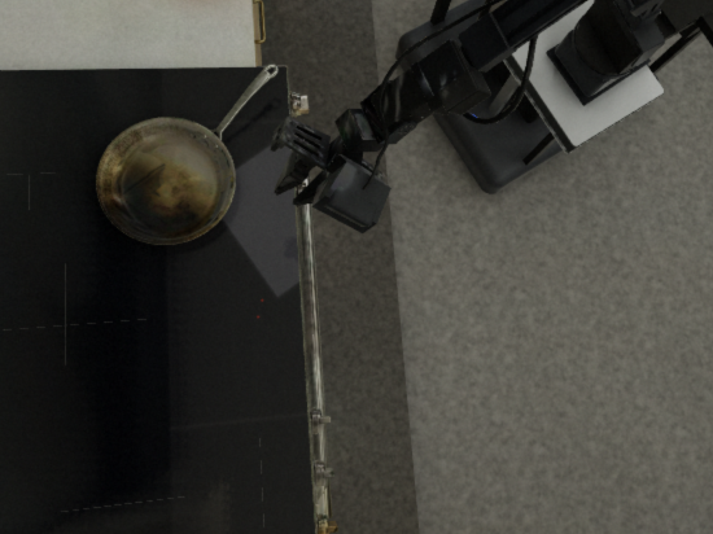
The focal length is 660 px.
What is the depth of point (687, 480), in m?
1.992
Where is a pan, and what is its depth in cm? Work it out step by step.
Pixel: (167, 191)
Edge pixels: (181, 118), (224, 214)
Size in pixels = sqrt((224 - 181)^2 + (214 - 118)^2) = 105 px
Actual size: about 17.0 cm
Distance from the camera = focal length * actual size / size in pixels = 660 * 17.0 / 105 = 106.9 cm
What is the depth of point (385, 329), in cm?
193.6
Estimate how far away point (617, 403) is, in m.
2.005
